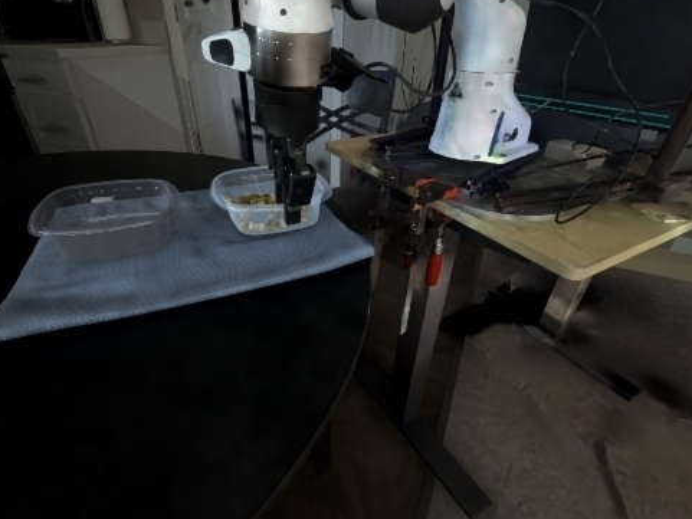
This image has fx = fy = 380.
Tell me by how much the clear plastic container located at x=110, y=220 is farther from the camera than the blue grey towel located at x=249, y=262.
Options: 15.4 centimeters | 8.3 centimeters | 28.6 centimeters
8.3 centimeters

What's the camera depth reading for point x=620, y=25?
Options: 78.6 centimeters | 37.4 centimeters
78.6 centimeters

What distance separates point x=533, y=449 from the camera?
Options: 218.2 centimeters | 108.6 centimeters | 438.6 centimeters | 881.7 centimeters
108.6 centimeters

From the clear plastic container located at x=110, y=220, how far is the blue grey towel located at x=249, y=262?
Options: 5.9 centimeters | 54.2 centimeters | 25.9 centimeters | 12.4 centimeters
25.9 centimeters

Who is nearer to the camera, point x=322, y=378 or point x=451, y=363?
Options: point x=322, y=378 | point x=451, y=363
point x=322, y=378

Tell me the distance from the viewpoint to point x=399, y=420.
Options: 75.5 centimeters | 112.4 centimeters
112.4 centimeters

